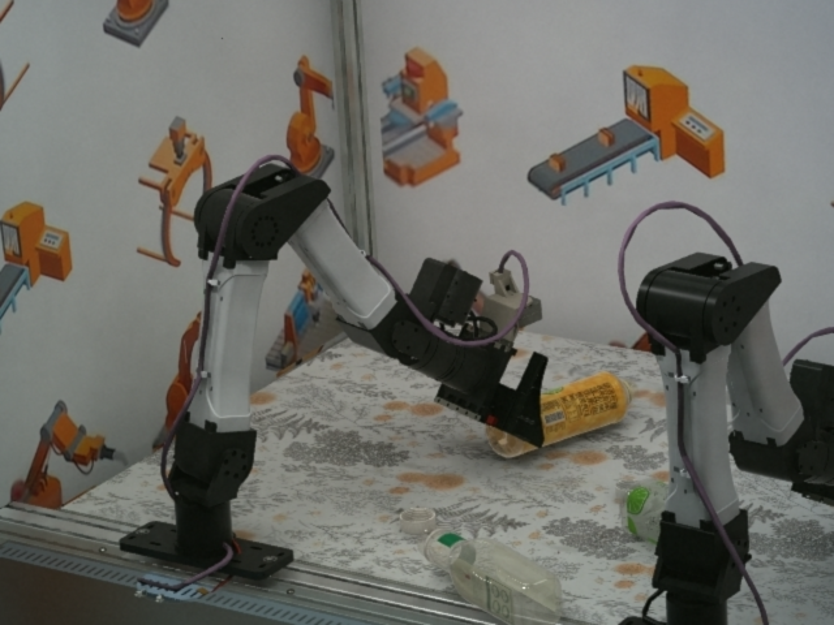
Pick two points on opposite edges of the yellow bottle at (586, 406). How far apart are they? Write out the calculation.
Physical size ≈ 6.2 cm
Endpoints: (578, 380), (594, 429)
Size in the image = √((594 − 578)² + (429 − 380)²) = 52 px
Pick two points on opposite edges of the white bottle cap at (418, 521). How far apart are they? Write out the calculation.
Physical size ≈ 3.9 cm
Endpoints: (400, 521), (434, 521)
Size in the image = 434 − 400 = 34 px
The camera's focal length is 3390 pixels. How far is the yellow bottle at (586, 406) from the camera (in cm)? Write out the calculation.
Distance = focal length × physical size ÷ size in the image = 3390 × 6.2 ÷ 52 = 404.2 cm
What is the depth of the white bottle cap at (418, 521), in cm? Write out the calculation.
Distance = focal length × physical size ÷ size in the image = 3390 × 3.9 ÷ 34 = 388.9 cm
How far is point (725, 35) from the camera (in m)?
4.14
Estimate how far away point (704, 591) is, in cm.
342.1
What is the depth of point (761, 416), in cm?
346.1
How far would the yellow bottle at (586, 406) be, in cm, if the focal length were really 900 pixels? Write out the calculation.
Distance = focal length × physical size ÷ size in the image = 900 × 6.2 ÷ 52 = 107.3 cm
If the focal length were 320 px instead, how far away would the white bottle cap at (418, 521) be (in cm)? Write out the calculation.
Distance = focal length × physical size ÷ size in the image = 320 × 3.9 ÷ 34 = 36.7 cm
